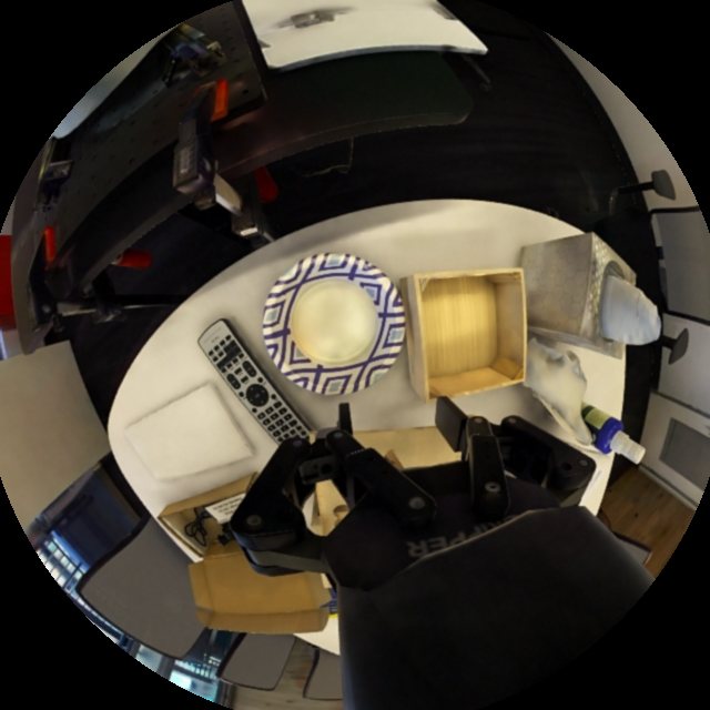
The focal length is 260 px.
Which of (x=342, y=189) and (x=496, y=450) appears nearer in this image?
(x=496, y=450)

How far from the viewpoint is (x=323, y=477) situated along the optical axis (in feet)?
0.357

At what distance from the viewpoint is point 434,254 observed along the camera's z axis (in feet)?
0.939

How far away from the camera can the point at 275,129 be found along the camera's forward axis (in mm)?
121

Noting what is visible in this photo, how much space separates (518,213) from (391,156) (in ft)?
2.983

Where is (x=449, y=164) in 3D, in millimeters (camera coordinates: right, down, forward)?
(434, -871, 905)

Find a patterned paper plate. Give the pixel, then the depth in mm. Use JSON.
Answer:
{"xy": [333, 324], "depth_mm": 295}

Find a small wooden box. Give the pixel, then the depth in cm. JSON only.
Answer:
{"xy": [472, 353], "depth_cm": 31.3}

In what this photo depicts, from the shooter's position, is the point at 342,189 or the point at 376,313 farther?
the point at 342,189

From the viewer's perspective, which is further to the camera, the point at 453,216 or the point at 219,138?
the point at 453,216

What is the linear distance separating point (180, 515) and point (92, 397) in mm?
1546

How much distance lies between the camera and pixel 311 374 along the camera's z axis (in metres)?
0.282

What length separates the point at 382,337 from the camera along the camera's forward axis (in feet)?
0.945

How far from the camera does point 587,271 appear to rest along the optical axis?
17.1 centimetres

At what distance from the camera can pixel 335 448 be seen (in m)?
0.104

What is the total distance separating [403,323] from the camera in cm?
26.5

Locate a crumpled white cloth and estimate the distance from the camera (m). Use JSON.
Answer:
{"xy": [559, 373], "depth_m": 0.260}

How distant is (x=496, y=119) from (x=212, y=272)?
65.70 inches

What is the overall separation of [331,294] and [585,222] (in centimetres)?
173.7

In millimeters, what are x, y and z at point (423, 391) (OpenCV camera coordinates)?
(72, 38, 263)
